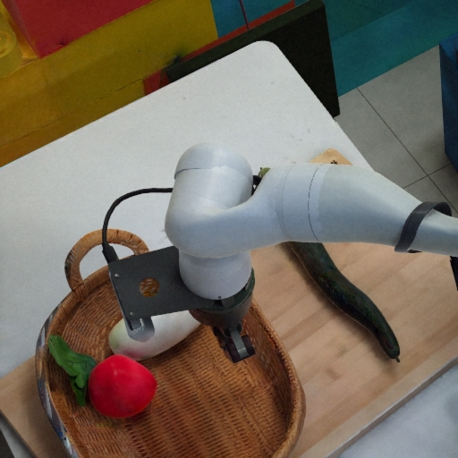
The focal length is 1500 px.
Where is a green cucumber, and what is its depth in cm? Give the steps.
Location: (370, 315)
Endpoints: (337, 307), (358, 288)
Size in the image = √((358 − 337)² + (307 − 288)²) = 28 px
Actual size ≈ 3.6 cm
Distance = focal length × actual size ÷ size in the image = 1500 × 3.6 ÷ 28 = 192.9 cm
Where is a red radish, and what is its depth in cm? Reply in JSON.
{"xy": [116, 385], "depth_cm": 178.9}
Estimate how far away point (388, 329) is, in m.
1.825
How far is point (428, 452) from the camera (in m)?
1.783
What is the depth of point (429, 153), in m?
2.731
